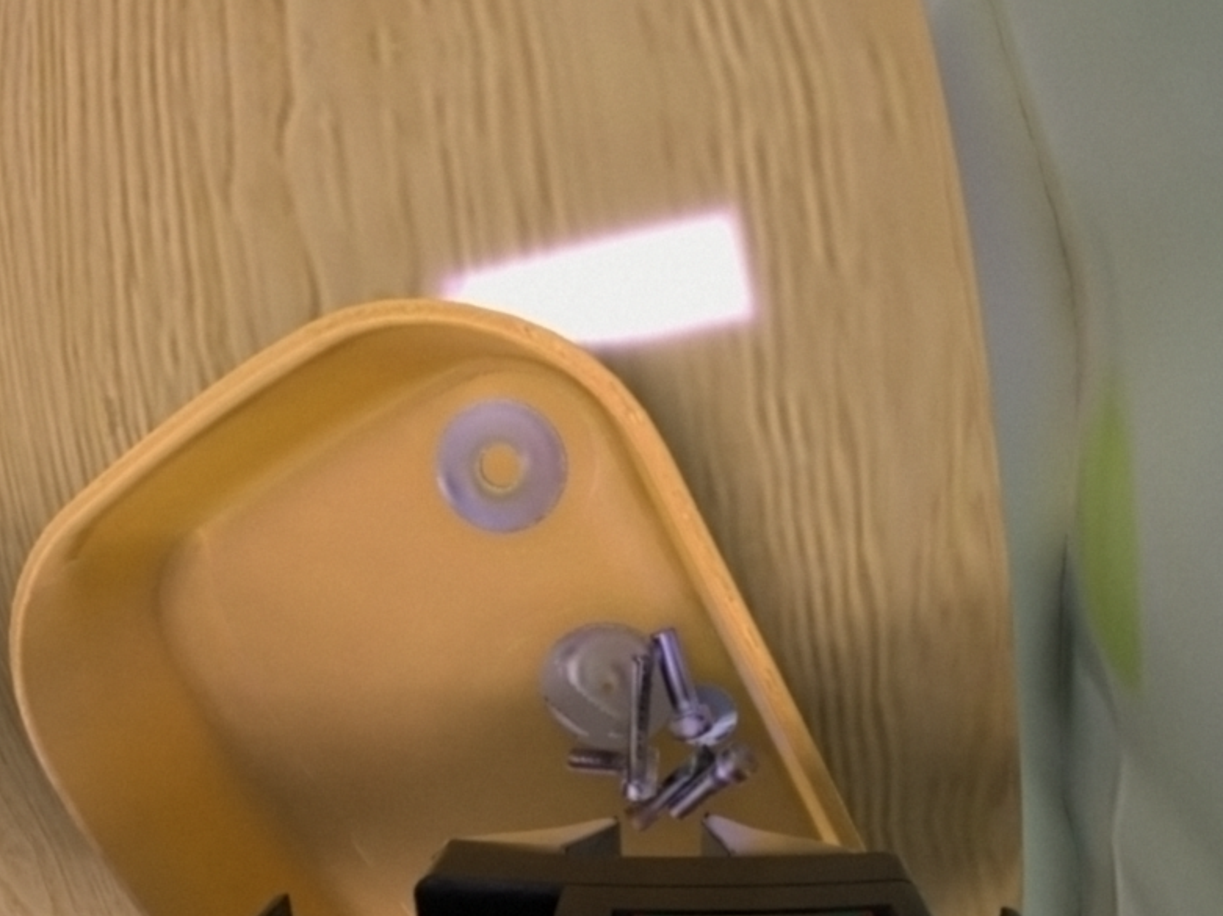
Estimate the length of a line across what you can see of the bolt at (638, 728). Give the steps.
True span ≈ 3.5 cm
Endpoints: (638, 656), (638, 800)
Span in pixels = 800 − 656 = 144 px
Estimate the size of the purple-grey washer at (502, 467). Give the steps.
True span ≈ 3.2 cm
Endpoints: (453, 418), (549, 514)
Span in pixels = √((549 − 453)² + (514 − 418)²) = 136 px
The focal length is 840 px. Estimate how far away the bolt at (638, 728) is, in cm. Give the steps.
Depth = focal length × true span / span in pixels = 840 × 3.5 / 144 = 20.4 cm
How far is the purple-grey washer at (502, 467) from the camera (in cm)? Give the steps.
Depth = focal length × true span / span in pixels = 840 × 3.2 / 136 = 19.8 cm
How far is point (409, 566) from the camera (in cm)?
20.1
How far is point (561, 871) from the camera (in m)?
0.105
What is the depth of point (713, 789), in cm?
20.6
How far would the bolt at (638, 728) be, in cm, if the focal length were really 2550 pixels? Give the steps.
Depth = focal length × true span / span in pixels = 2550 × 3.5 / 144 = 62.0 cm
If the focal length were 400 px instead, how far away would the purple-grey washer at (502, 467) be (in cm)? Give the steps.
Depth = focal length × true span / span in pixels = 400 × 3.2 / 136 = 9.4 cm
